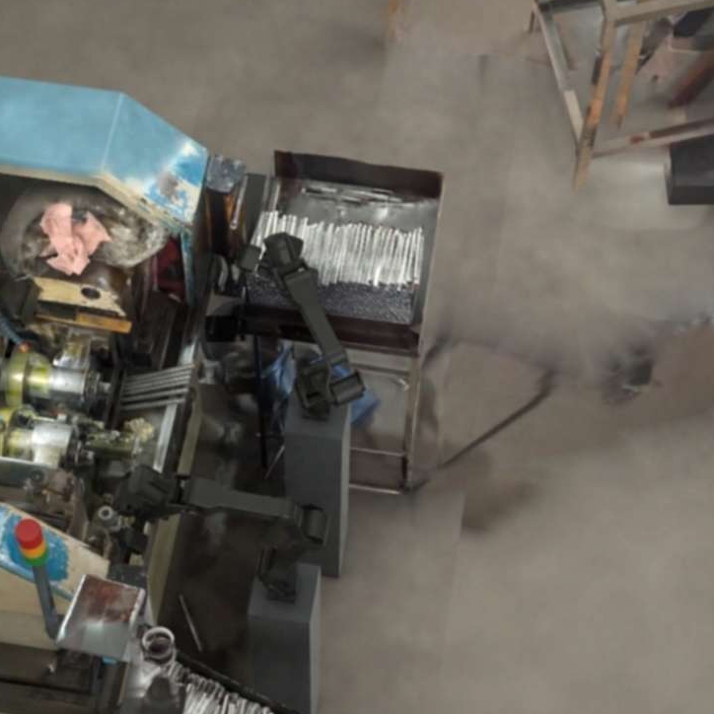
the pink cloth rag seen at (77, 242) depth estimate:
402 cm
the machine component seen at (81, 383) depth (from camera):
405 cm
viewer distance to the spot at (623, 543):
509 cm
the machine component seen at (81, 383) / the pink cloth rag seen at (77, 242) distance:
31 cm
